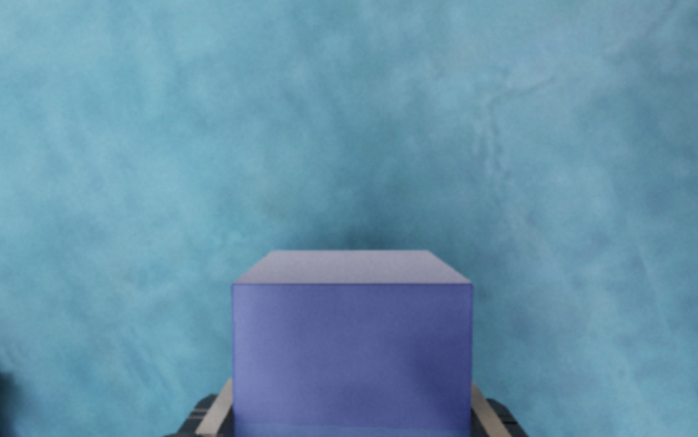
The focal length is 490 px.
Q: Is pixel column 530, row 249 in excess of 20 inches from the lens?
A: Nope.
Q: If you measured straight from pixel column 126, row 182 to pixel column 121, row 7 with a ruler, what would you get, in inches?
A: 2.8
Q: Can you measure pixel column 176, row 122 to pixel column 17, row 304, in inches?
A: 4.2
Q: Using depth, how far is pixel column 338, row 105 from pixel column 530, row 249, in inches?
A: 3.9
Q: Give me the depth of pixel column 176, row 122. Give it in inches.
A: 8.0
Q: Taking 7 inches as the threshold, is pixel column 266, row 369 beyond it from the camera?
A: Nope.
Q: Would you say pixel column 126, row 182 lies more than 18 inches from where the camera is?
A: Nope.
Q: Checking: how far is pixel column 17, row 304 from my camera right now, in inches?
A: 8.1
